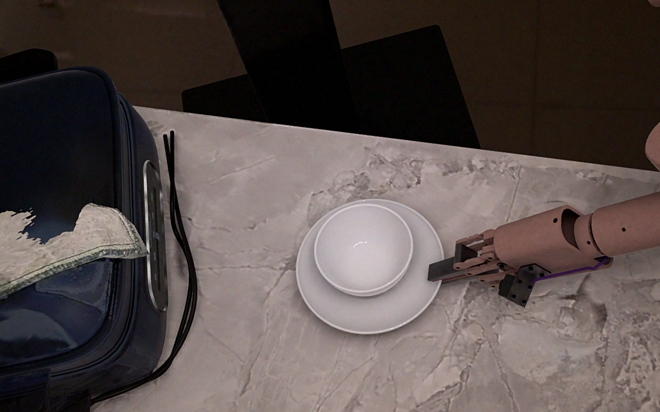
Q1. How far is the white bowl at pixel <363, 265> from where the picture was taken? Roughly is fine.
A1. around 92 cm

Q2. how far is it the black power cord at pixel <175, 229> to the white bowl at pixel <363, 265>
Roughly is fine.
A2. around 25 cm

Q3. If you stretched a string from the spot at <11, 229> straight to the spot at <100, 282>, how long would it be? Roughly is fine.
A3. around 12 cm

